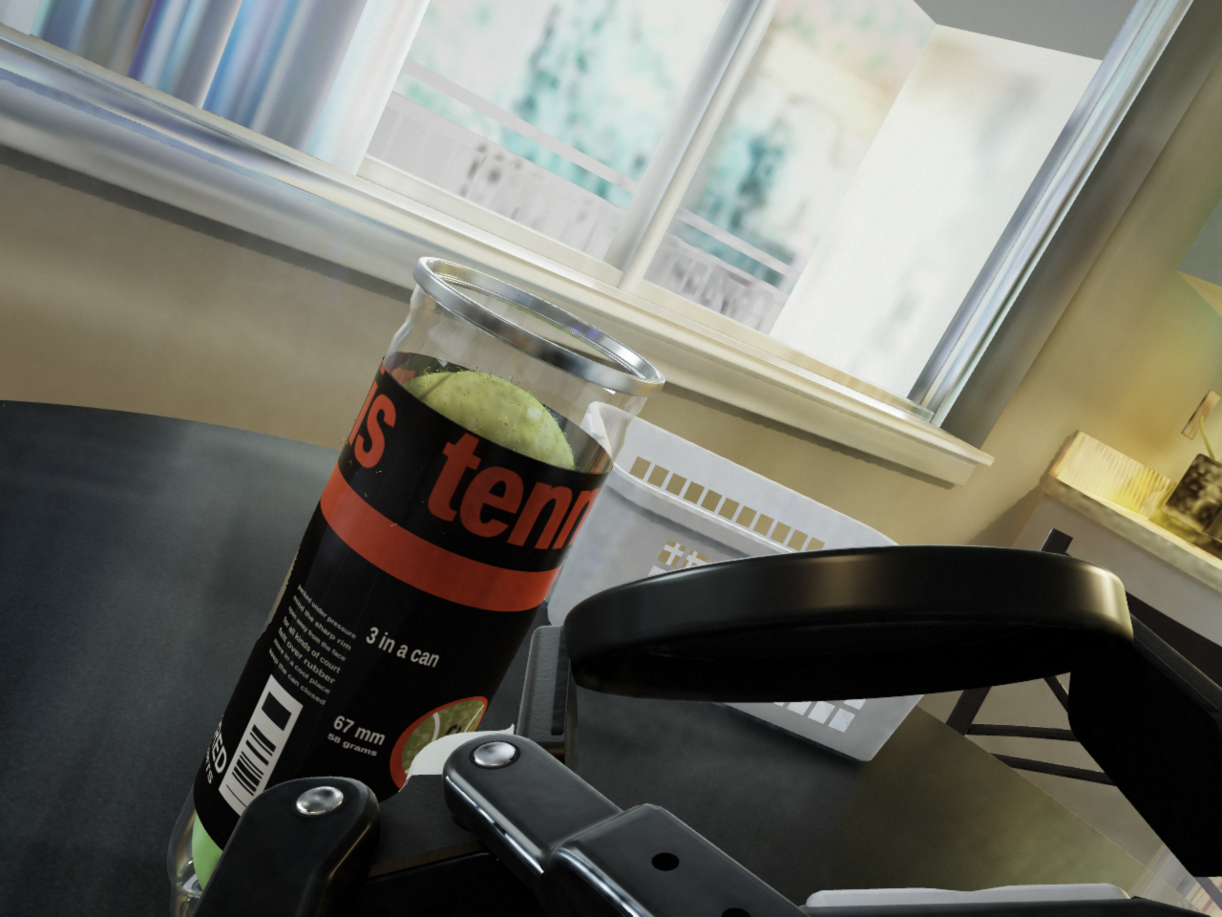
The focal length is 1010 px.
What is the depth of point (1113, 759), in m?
0.146
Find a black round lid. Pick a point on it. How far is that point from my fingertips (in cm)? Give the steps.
Where the fingertips would meet: at (811, 641), depth ≈ 16.9 cm
Black round lid: at (884, 626), depth ≈ 15.9 cm
Ahead = object depth - fingertip depth = 15.9 - 16.9 = -1.0 cm
Right of the fingertips ≈ 0.9 cm
Down from the fingertips ≈ -0.4 cm
Total distance = √(ahead² + right² + down²) = √((-1.0)² + 0.9² + (-0.4)²) = 1.4 cm
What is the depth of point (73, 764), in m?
0.354
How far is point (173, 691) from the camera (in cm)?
41.5
